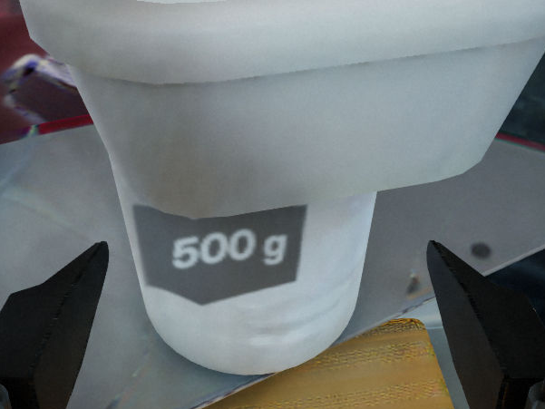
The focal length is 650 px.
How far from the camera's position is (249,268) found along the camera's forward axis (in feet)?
0.657

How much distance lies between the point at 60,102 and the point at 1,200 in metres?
0.224

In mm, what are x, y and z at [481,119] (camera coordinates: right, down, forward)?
(46, -19, 143)

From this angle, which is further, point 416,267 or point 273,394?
point 416,267

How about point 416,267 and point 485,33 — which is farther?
point 416,267

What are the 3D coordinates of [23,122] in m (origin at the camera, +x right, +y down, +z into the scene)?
(-0.195, -0.064, 0.506)

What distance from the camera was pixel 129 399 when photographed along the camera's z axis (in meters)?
0.242

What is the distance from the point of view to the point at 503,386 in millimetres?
121

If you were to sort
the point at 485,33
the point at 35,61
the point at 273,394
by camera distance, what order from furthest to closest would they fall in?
the point at 35,61 > the point at 273,394 > the point at 485,33

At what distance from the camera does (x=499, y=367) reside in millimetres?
122

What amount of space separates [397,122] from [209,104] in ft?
0.135

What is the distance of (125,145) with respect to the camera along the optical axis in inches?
5.25

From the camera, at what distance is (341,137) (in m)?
0.135

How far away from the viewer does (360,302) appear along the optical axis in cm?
27.6

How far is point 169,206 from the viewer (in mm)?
146

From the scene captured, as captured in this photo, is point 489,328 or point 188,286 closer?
point 489,328

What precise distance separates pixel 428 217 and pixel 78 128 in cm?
19.8

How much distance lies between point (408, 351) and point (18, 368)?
0.192 metres

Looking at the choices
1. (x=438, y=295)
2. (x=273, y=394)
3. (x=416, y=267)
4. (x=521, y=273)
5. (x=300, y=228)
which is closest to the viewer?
(x=438, y=295)

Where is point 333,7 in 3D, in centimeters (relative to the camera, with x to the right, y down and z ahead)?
(1.0, -3.3, 10.7)

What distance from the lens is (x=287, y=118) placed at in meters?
0.126

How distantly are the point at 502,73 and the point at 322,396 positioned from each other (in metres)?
0.171
